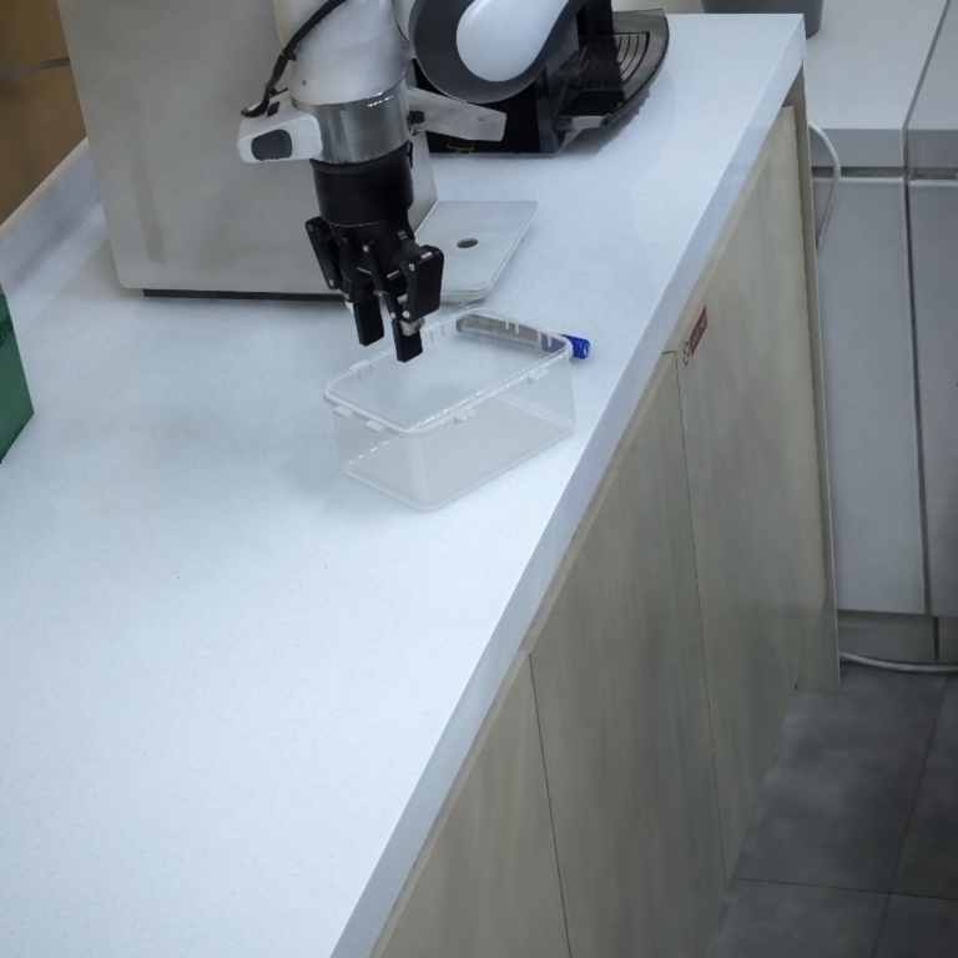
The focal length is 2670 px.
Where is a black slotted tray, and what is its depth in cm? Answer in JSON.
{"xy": [598, 66], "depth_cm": 262.6}
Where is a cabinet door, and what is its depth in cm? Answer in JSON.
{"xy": [734, 518], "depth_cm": 264.3}
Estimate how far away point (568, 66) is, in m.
2.542
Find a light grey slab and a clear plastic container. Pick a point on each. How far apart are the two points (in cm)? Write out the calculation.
Light grey slab: at (460, 301), depth ≈ 230.2 cm
Clear plastic container: at (527, 394), depth ≈ 204.5 cm
Gap across the image ≈ 10.3 cm
Depth gap = 230.2 - 204.5 = 25.7 cm
Total distance = √(gap across the image² + depth gap²) = √(10.3² + 25.7²) = 27.7 cm
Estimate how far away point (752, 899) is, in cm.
289.6
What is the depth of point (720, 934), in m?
2.854
